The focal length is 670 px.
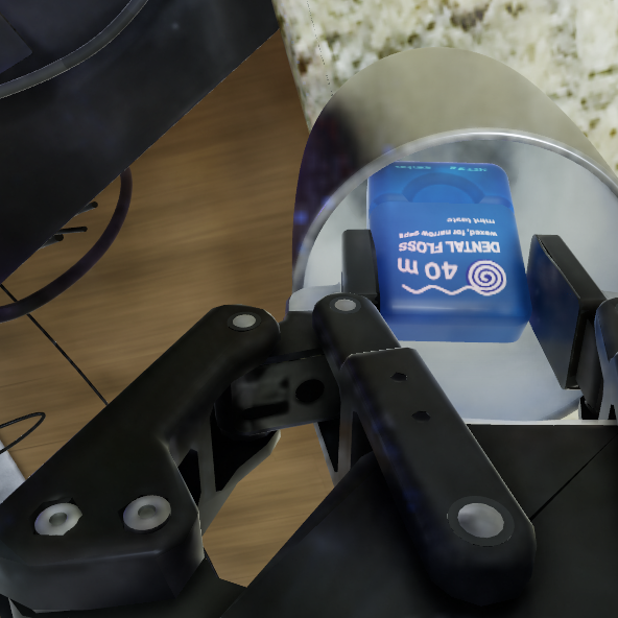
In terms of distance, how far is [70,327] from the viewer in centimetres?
129.8

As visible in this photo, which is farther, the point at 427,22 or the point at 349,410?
the point at 427,22

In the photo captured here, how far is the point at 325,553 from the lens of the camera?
0.08m

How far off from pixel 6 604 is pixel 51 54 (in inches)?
12.62

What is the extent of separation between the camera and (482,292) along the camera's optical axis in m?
0.16

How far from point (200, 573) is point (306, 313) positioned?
5.8 centimetres

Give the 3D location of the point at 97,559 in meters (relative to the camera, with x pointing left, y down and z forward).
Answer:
(0.023, 0.027, 0.079)

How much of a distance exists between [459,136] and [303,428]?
128.6 cm

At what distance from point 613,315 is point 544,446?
38mm

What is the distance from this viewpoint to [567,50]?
0.22 metres

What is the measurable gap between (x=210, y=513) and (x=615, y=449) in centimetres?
6.3

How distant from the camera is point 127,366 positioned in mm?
1335

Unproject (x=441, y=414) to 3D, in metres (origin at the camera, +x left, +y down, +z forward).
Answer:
(-0.018, 0.014, 0.090)

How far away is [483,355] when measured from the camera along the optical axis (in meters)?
0.19

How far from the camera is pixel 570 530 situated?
0.08 m

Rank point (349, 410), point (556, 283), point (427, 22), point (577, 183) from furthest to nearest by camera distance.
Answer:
point (427, 22), point (577, 183), point (556, 283), point (349, 410)

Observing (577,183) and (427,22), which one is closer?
(577,183)

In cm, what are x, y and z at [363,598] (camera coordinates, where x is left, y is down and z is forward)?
(-0.6, 3.0, 7.5)

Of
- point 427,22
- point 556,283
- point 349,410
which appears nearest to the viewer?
point 349,410

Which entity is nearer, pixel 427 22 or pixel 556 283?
pixel 556 283

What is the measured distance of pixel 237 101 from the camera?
1.06m

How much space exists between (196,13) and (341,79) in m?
0.14

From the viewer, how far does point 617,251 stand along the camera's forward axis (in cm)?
15.9
